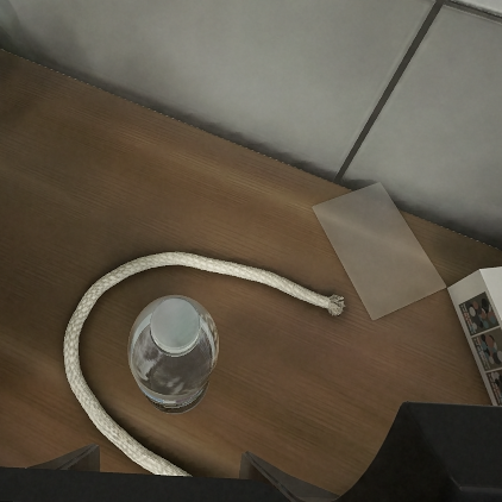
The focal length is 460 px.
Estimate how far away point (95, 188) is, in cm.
52.3
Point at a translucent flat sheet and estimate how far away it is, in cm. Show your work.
Location: (380, 228)
Opposite edges: (350, 192), (409, 304)
Span in pixels = √((409 − 350)² + (304 − 192)²) = 127 px
True span ≈ 13.5 cm
Distance from the camera = focal length × true span ÷ span in pixels = 460 × 13.5 ÷ 127 = 48.9 cm
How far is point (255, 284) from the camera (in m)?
0.474
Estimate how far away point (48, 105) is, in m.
0.580
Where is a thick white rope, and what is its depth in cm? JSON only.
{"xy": [82, 390], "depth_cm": 40.7}
